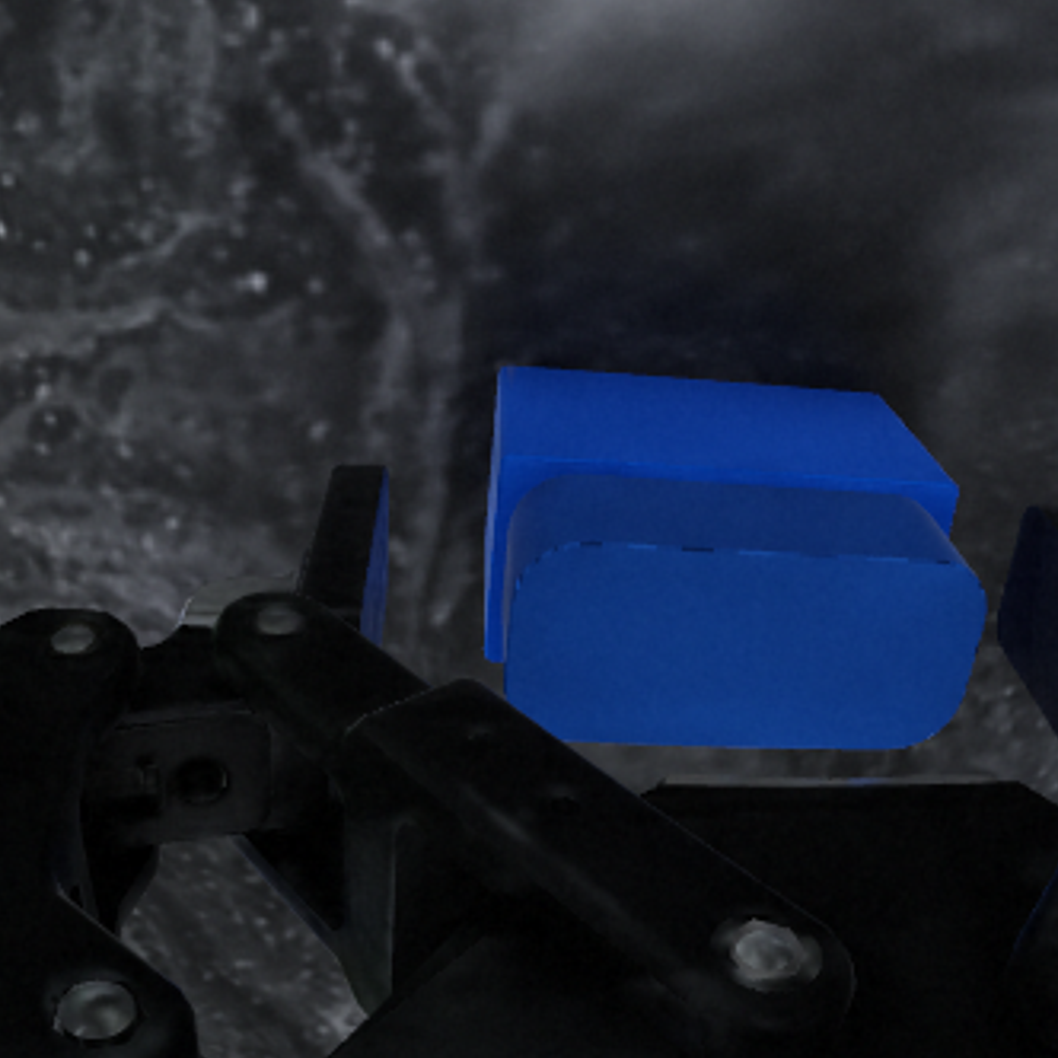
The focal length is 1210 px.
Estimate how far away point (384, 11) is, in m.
0.171
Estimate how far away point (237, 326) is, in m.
0.188
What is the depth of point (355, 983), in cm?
10.1
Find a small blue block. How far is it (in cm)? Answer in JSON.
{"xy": [597, 524], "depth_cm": 14.2}
